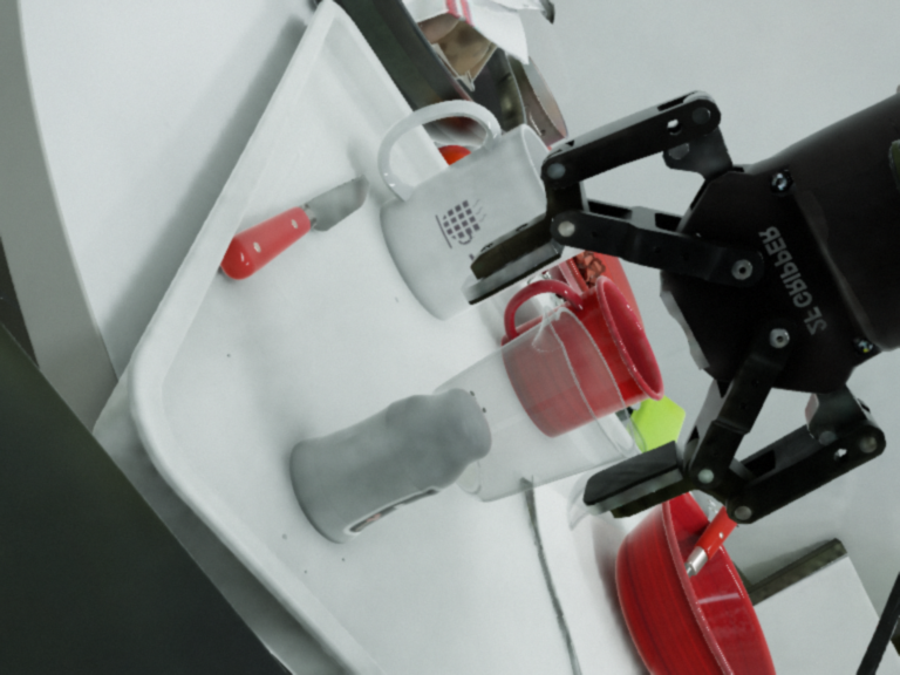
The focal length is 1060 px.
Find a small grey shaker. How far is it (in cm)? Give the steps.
Pixel: (374, 464)
Edge pixels: (298, 504), (483, 411)
Size in the image = sqrt((483 - 298)**2 + (504 - 411)**2) = 207 px
Physical size ~ 7.7 cm
Distance = focal length * physical size / size in the image = 1060 * 7.7 / 207 = 39.4 cm
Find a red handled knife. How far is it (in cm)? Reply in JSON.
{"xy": [239, 256], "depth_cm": 41.8}
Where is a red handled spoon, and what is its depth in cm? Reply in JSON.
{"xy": [707, 546], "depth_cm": 73.2}
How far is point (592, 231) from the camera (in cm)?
35.0
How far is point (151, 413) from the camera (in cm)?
29.6
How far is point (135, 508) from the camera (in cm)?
23.1
